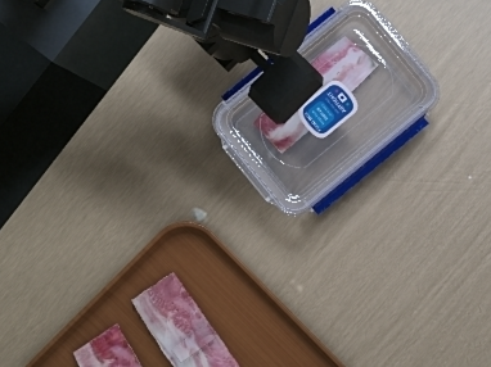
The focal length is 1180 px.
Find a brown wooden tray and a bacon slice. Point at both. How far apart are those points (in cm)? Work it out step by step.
Brown wooden tray: at (216, 286), depth ≈ 125.1 cm
Bacon slice: at (185, 329), depth ≈ 124.2 cm
Difference across the image ≈ 5.4 cm
Depth difference = 125.1 - 124.2 = 0.9 cm
Total distance = √(difference across the image² + depth difference²) = √(5.4² + 0.9²) = 5.5 cm
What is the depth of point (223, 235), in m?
1.260
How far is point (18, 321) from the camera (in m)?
1.250
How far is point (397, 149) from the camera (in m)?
1.270
